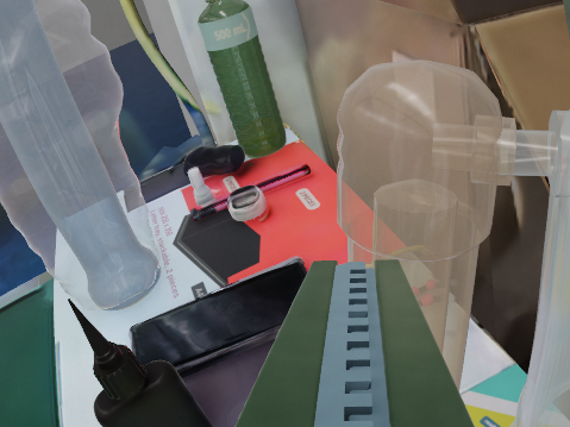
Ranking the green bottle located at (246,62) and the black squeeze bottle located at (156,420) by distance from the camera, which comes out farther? green bottle
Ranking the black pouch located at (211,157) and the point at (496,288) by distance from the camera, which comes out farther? black pouch located at (211,157)
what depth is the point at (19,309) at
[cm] 63.7
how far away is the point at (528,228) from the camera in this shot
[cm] 49.2
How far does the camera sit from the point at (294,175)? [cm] 63.8
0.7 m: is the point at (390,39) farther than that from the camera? No.
